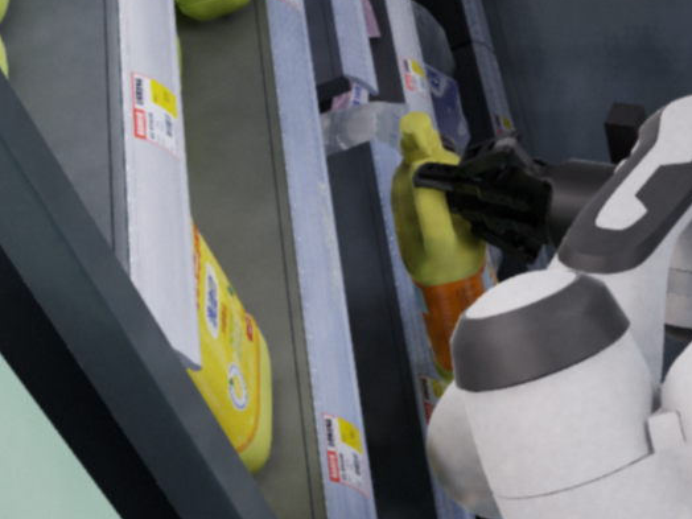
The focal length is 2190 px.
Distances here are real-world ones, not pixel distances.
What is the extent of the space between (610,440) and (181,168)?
313 millimetres

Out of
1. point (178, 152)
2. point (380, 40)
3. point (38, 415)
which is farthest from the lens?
point (380, 40)

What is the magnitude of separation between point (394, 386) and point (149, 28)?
2.114ft

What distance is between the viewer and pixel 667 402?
1.218 m

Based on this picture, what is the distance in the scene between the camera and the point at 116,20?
140.2 centimetres

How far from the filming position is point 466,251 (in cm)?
179.7

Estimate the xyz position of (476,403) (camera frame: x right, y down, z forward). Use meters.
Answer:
(0.073, 0.081, 1.229)

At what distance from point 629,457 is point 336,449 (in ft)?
1.176

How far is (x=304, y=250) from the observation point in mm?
1683

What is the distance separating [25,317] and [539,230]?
28.92 inches

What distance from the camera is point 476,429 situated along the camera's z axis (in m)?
1.239

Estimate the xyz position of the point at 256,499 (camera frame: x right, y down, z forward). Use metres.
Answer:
(-0.050, 0.136, 1.242)

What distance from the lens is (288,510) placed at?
1492 millimetres

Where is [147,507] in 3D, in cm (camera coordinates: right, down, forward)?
(-10.9, 13.6, 120.3)

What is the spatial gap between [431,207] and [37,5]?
1.448 feet

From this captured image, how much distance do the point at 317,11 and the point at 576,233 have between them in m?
0.895

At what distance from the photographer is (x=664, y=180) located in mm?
1484

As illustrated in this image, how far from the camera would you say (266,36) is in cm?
189.5

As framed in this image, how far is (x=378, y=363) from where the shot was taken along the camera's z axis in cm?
199.9

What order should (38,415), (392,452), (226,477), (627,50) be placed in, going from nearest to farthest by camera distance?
1. (38,415)
2. (226,477)
3. (392,452)
4. (627,50)

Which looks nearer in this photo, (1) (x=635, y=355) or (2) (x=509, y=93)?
(1) (x=635, y=355)

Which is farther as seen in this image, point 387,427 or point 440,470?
point 387,427

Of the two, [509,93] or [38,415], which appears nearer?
[38,415]
